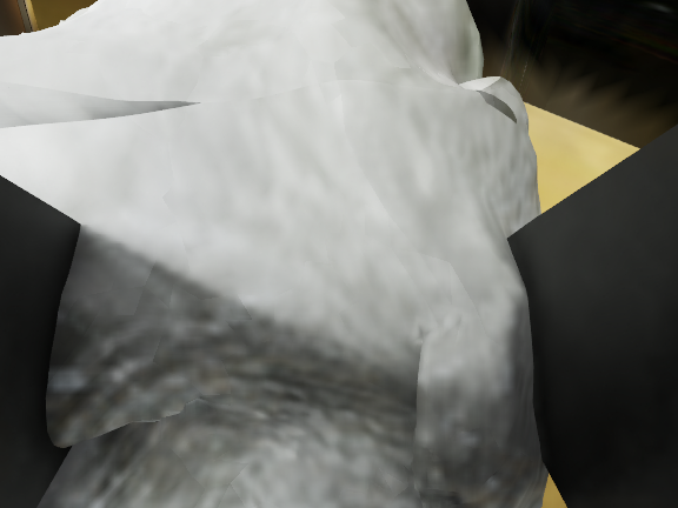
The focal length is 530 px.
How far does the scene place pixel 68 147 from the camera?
2.54 inches

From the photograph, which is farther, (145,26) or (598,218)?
(145,26)

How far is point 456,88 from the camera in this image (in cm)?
7.3

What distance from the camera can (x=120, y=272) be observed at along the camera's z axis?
6.1cm

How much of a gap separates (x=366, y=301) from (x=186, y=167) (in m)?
0.028

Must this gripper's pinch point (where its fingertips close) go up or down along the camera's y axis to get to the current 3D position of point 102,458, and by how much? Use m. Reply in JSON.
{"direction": "down", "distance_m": 0.020}

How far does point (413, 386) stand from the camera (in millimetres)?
62

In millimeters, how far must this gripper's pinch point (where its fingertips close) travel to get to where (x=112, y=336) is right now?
31

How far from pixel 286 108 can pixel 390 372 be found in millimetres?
34

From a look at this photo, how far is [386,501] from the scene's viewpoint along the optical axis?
69mm

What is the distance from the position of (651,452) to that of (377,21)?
0.059 meters

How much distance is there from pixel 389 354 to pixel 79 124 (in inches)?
1.88

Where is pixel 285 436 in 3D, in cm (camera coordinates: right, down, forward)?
(-0.7, 2.4, 7.0)

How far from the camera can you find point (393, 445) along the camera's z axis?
0.222 ft

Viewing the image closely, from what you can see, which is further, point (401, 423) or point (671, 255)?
point (401, 423)

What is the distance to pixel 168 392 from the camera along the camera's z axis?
6.0cm

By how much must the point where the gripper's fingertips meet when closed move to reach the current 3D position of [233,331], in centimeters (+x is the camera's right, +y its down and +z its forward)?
(-0.6, 0.4, -2.0)

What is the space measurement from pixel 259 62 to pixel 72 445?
0.170 ft

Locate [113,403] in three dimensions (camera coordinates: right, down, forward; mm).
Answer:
(-25, 16, 57)

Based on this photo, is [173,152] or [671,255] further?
[173,152]

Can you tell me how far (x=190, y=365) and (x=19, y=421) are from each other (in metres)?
0.018

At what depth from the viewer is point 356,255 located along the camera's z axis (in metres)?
0.062

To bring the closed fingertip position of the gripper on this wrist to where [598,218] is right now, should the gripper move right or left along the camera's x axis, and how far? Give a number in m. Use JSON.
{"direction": "right", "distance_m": 0.030}

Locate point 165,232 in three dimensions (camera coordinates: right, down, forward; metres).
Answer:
(-0.021, -0.003, 0.064)

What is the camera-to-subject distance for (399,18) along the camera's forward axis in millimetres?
82
